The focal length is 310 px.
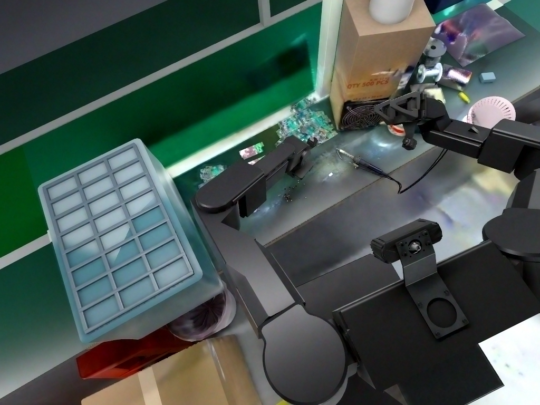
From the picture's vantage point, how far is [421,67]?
40.79 inches

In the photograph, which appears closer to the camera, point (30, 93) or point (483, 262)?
point (483, 262)

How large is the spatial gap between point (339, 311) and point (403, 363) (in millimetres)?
103

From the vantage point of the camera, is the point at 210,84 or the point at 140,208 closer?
the point at 140,208

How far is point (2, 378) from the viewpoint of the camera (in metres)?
0.900

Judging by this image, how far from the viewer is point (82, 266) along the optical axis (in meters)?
0.730

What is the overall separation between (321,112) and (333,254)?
0.792 metres

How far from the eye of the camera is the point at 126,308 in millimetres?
687

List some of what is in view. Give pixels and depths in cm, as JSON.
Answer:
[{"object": "antistatic bag", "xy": [482, 32], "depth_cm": 119.8}, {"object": "brown cardboard box", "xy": [367, 54], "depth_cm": 81.6}]

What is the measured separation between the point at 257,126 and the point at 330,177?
0.338m

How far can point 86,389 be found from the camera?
4.848ft

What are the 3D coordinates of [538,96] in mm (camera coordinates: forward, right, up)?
(1908, 1660, 658)

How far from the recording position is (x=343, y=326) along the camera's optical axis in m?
0.458

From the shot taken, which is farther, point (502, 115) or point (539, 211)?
point (502, 115)

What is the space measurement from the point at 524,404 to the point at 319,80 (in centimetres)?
162.9

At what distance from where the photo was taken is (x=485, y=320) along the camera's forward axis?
0.425 m

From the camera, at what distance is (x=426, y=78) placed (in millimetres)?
1189

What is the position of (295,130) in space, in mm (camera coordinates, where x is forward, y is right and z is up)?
(1126, 92, 263)
